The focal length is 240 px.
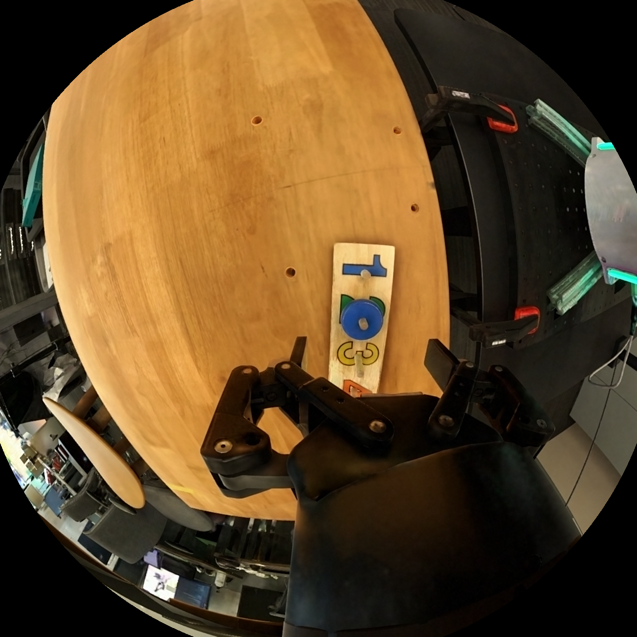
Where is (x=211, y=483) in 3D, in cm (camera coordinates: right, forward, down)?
(-21.6, 35.8, 33.3)

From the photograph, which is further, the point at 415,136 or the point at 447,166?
the point at 447,166

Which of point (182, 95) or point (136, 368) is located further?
point (136, 368)

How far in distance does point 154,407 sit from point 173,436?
0.063 meters

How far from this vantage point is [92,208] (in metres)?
0.189

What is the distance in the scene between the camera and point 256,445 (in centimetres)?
6.6

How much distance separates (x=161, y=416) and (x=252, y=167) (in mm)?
369

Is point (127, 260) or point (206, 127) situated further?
point (127, 260)

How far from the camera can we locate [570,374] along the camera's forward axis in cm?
24.1

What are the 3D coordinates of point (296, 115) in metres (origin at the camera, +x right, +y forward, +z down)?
(-0.021, 0.162, -0.190)

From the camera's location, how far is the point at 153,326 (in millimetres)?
242

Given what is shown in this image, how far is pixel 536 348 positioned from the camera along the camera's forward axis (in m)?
0.227

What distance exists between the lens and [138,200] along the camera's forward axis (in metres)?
0.190

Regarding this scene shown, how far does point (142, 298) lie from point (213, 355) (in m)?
0.117

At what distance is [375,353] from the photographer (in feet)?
0.741

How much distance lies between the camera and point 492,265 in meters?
0.197

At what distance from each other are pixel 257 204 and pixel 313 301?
4.18 inches
